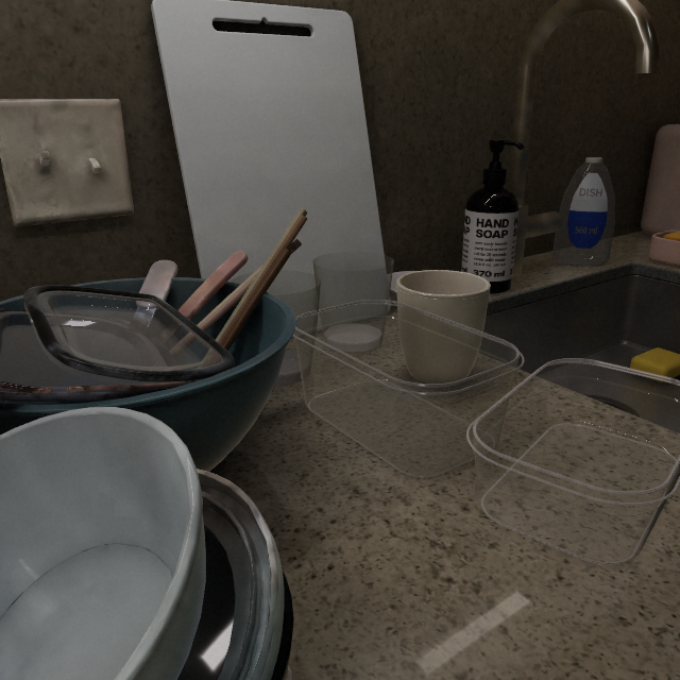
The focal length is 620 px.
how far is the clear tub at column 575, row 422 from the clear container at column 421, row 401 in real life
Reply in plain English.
Around 18.5 centimeters, point to point.
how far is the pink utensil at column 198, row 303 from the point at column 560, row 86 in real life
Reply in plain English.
Around 79.9 centimeters, point to point.
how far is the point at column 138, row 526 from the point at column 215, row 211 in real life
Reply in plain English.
Around 45.7 centimeters, point to point.
